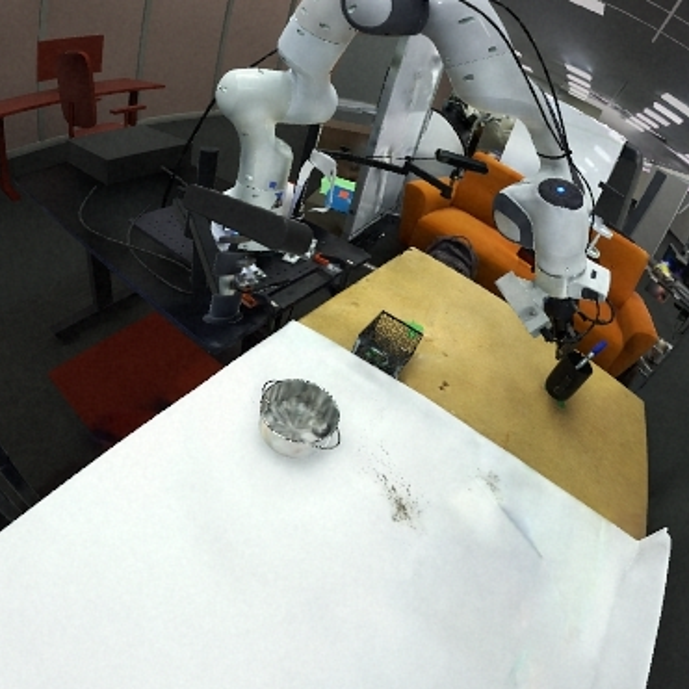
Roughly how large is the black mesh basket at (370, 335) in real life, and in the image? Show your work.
Actual span ≈ 11.2 cm
Edge pixels: (364, 329), (412, 358)
Apparent span = √((412 - 364)² + (358 - 329)²) = 56 px
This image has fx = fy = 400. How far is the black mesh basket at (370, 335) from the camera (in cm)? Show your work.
Depth = focal length · actual span / apparent span = 400 · 11.2 / 56 = 80.0 cm
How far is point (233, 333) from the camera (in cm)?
73.1
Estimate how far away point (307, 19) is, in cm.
46.6
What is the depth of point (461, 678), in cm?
38.0
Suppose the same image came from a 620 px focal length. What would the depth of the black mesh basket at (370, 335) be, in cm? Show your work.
Depth = focal length · actual span / apparent span = 620 · 11.2 / 56 = 124.0 cm
